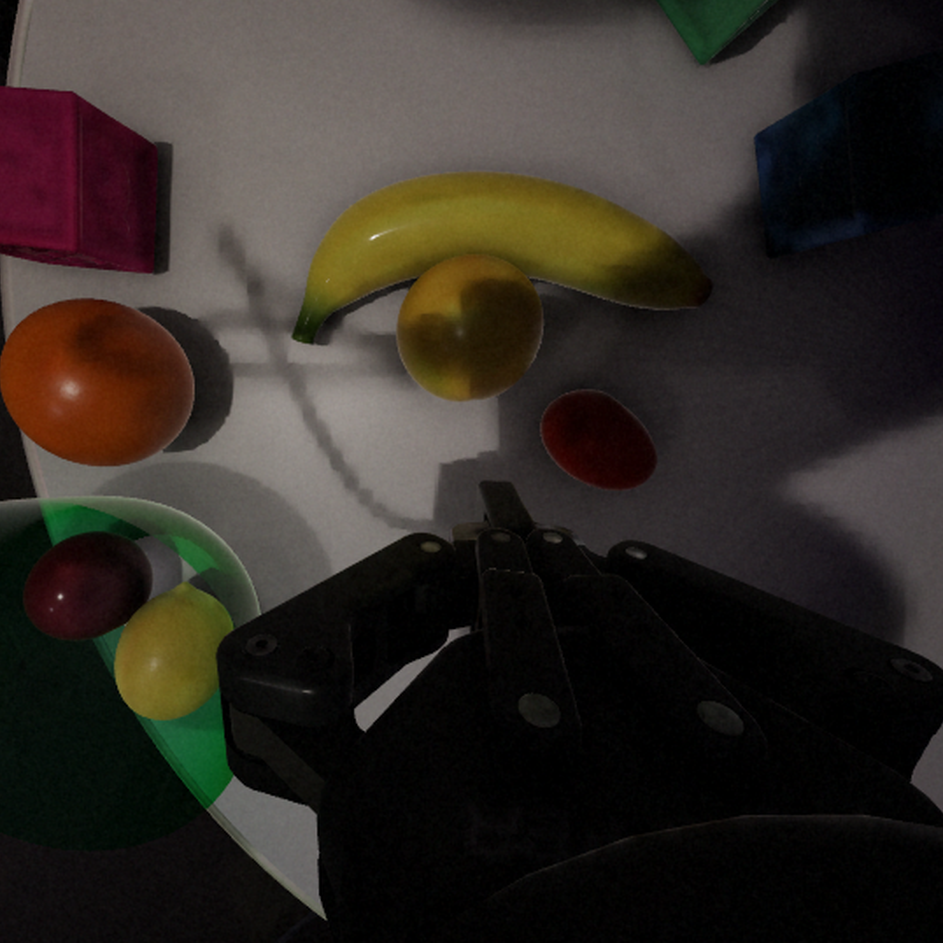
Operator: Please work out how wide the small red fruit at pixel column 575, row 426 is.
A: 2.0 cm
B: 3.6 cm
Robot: B
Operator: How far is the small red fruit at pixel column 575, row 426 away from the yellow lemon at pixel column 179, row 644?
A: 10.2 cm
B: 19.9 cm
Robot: B
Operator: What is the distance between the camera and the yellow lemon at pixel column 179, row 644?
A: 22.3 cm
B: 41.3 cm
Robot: A
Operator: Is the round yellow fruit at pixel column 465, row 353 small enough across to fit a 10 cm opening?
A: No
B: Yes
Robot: B
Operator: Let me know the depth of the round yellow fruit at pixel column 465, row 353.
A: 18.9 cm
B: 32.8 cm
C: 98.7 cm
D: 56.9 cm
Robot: A
